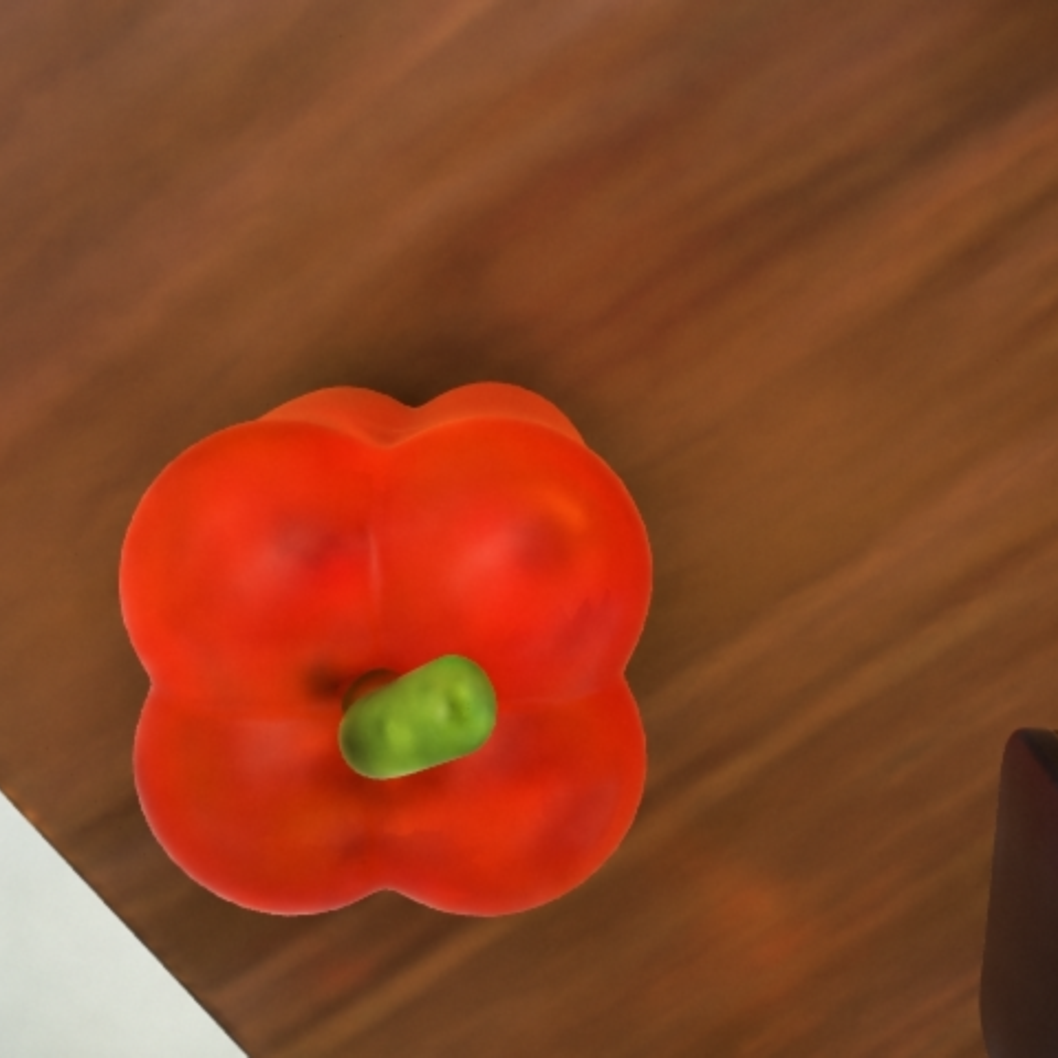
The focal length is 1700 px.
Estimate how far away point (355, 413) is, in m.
0.160
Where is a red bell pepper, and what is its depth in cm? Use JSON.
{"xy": [455, 651], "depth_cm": 13.5}
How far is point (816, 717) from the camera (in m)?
0.199
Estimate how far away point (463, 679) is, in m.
0.120
